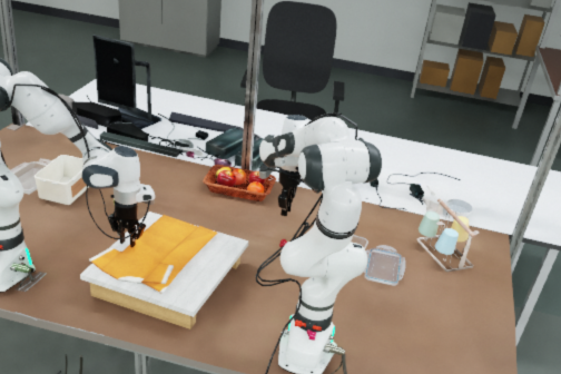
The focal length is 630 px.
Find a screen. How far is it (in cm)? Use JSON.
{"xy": [114, 57], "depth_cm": 305.8}
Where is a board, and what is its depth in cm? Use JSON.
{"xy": [192, 288], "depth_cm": 205.9}
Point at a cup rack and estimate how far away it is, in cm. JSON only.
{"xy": [453, 215], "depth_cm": 246.3}
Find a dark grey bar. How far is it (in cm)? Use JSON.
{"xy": [203, 124], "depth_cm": 328.4}
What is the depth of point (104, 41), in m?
3.030
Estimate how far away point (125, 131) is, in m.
3.071
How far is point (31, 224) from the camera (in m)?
2.425
